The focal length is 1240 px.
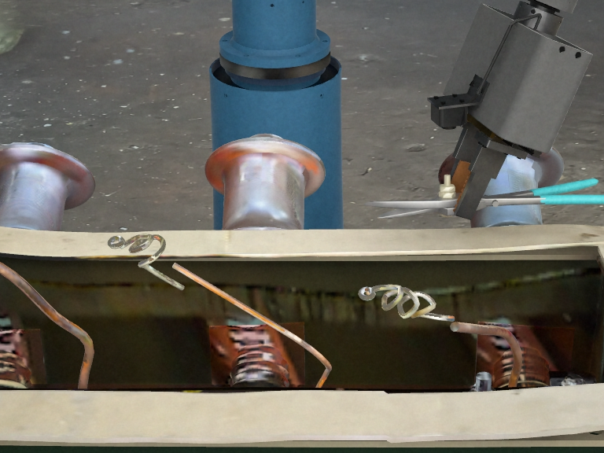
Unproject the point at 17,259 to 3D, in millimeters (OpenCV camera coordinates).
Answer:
(-251, 29, 1096)

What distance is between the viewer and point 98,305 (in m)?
1.118

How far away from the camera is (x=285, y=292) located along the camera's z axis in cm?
111.1

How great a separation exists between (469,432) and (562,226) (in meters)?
0.354

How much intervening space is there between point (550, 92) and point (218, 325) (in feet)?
1.229

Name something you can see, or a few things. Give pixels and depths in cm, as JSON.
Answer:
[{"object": "teal handled metal snips", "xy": [546, 197], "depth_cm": 103.6}]

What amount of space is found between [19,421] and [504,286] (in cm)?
46.9

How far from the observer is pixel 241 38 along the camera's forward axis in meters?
1.468

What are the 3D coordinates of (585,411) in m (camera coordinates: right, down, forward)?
(0.185, 0.121, 0.809)

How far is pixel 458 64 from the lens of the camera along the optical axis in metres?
1.048

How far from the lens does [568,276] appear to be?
1092mm

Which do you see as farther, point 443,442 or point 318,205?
point 318,205

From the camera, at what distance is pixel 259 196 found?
3.927ft

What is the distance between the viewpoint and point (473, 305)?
1114 mm

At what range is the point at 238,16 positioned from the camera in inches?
57.47

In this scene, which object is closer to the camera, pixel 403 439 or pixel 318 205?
pixel 403 439

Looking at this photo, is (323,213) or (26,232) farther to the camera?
(323,213)

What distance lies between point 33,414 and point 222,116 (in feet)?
2.368
